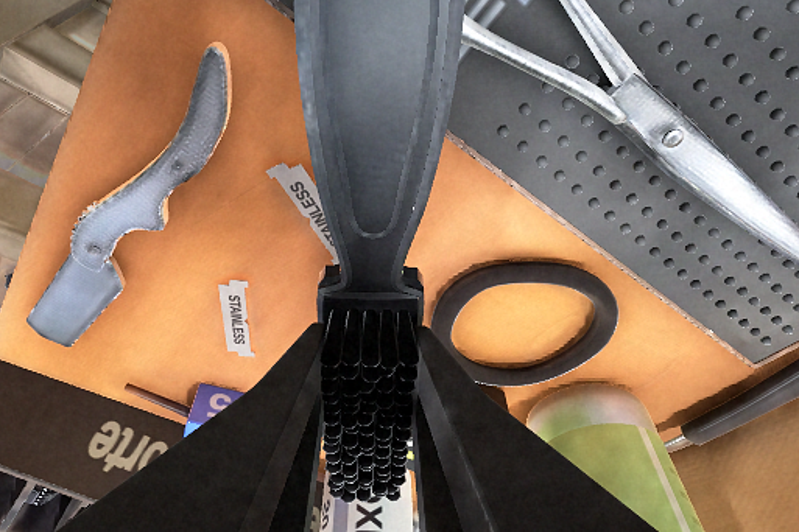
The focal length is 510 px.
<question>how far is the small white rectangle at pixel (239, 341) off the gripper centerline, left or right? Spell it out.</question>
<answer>Left by fifty-four millimetres</answer>
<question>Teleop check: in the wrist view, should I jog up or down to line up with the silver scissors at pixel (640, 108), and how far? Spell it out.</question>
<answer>Up by forty-one millimetres</answer>
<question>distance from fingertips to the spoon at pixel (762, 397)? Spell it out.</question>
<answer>One hundred ninety-one millimetres</answer>
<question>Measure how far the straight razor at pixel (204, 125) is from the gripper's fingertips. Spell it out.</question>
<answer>Seventy-eight millimetres</answer>
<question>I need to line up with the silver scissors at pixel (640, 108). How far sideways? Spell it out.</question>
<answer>Right by sixty-nine millimetres</answer>
